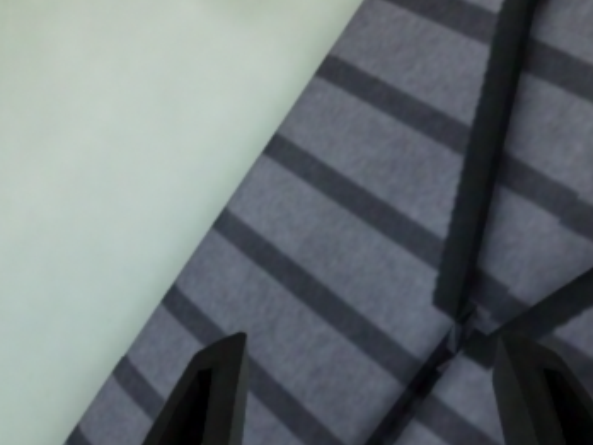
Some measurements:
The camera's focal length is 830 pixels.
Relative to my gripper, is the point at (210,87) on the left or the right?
left
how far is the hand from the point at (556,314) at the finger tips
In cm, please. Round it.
7
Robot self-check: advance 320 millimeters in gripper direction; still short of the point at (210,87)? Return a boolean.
false
